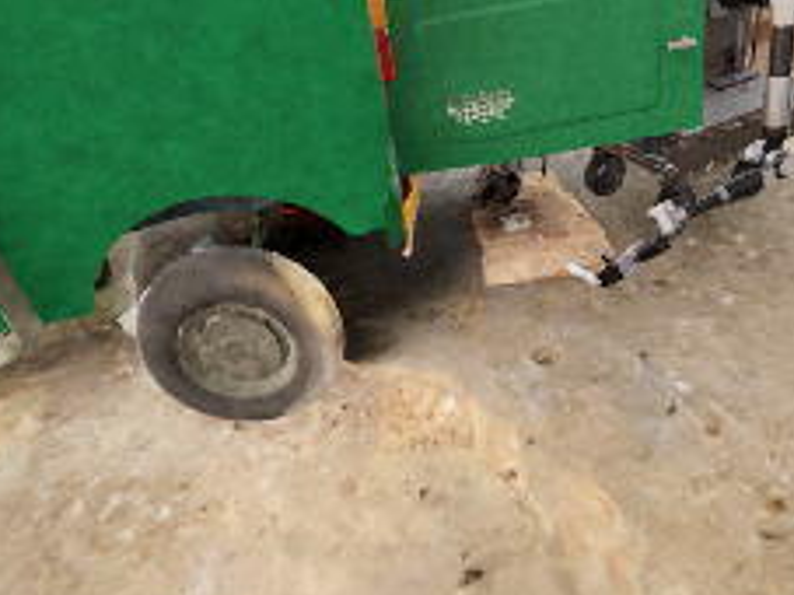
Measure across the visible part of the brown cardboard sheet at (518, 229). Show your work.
True span ≈ 36.8 cm
Opposite edges: (479, 237), (590, 217)
Apparent span = √((590 − 479)² + (237 − 217)²) = 113 px
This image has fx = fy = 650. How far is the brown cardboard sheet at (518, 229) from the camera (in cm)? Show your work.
Distance = focal length × true span ÷ apparent span = 650 × 36.8 ÷ 113 = 211.7 cm
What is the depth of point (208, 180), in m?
1.284
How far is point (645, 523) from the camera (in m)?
1.195
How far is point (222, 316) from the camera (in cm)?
141.9
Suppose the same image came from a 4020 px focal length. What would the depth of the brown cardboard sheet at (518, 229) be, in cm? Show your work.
Distance = focal length × true span ÷ apparent span = 4020 × 36.8 ÷ 113 = 1309.2 cm
